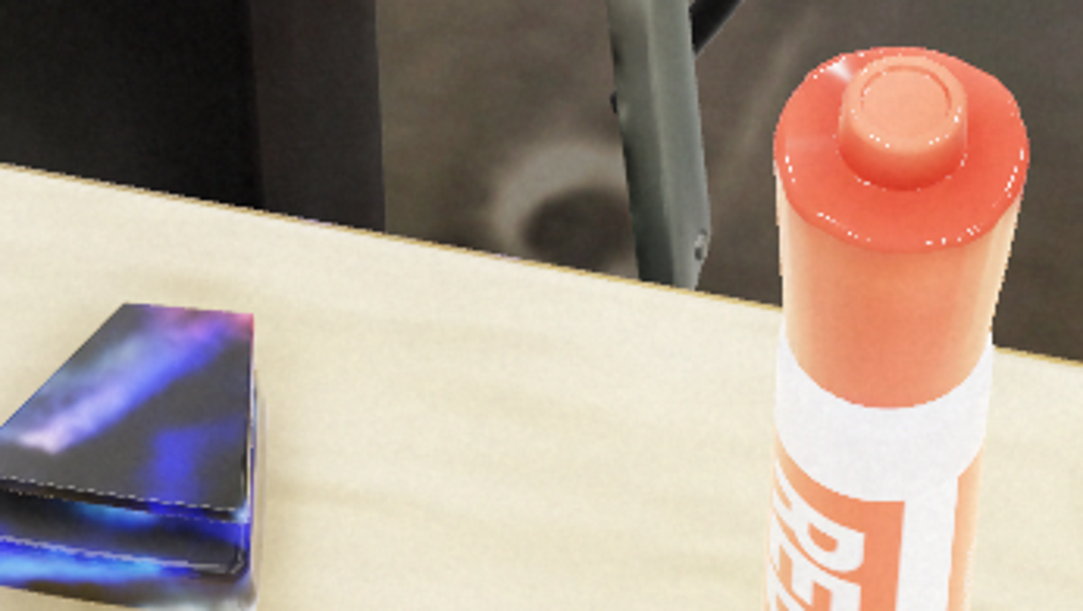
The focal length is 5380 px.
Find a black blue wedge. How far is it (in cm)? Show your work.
Pixel: (57, 487)
Opposite edges: (97, 604), (124, 304)
Size in pixels = sqrt((124 - 97)^2 + (604 - 304)^2) = 301 px
Actual size: about 2.8 cm
Distance = focal length * actual size / size in pixels = 5380 * 2.8 / 301 = 50.0 cm
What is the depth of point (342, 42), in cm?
99.2
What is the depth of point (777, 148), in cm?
38.7
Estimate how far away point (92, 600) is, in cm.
49.6
